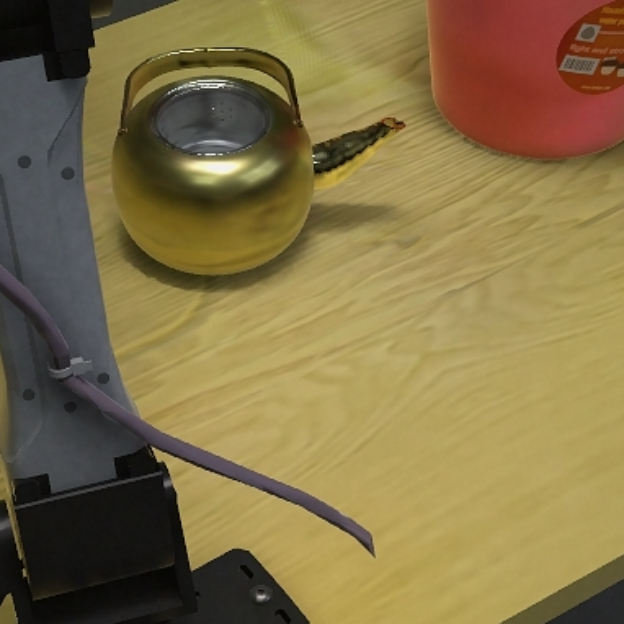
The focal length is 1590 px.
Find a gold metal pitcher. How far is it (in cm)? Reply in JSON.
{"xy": [182, 234], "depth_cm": 98.7}
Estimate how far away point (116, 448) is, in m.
0.692
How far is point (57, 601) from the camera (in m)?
0.742
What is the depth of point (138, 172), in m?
0.985
